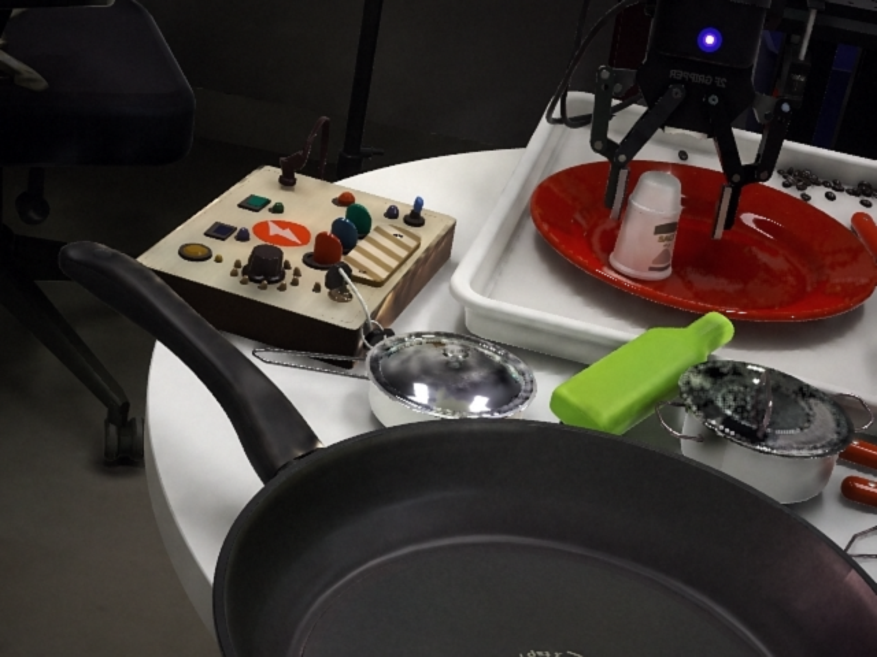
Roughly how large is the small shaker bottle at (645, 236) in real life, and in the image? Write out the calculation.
Physical size ~ 5.8 cm
Opposite edges: (637, 278), (652, 200)
Size in the image = sqrt((652 - 637)**2 + (278 - 200)**2) = 79 px
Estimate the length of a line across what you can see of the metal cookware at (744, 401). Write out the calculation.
Physical size ~ 10.0 cm
Opposite edges: (678, 379), (846, 435)
Size in the image = sqrt((846 - 678)**2 + (435 - 379)**2) = 177 px
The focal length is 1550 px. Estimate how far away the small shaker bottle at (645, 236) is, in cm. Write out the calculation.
Depth = focal length * physical size / size in the image = 1550 * 5.8 / 79 = 113.8 cm
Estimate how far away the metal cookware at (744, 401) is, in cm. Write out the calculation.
Depth = focal length * physical size / size in the image = 1550 * 10.0 / 177 = 87.6 cm
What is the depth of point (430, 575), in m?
0.76
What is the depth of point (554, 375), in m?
0.97
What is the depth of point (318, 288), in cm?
95.9
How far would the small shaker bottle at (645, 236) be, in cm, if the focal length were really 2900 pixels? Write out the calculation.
Depth = focal length * physical size / size in the image = 2900 * 5.8 / 79 = 212.9 cm
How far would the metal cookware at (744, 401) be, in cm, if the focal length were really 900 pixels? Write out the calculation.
Depth = focal length * physical size / size in the image = 900 * 10.0 / 177 = 50.8 cm
